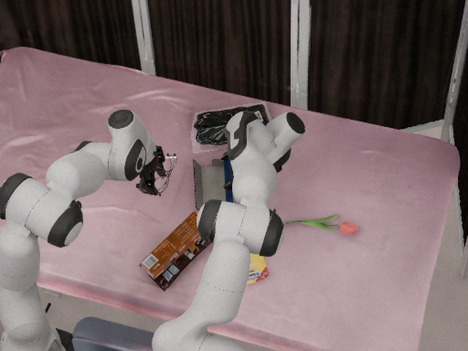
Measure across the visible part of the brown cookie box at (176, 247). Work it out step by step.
True span ~ 6.5 cm
Edges: (166, 237), (182, 254)
Span in the image = sqrt((182 - 166)**2 + (254 - 237)**2) = 23 px
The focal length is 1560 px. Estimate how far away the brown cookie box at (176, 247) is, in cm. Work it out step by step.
Depth = focal length * true span / span in the image = 1560 * 6.5 / 23 = 440.9 cm
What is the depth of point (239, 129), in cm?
407.3
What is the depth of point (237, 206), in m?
3.827
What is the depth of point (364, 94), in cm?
496.8
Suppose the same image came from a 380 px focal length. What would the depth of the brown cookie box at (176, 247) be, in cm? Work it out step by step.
Depth = focal length * true span / span in the image = 380 * 6.5 / 23 = 107.4 cm
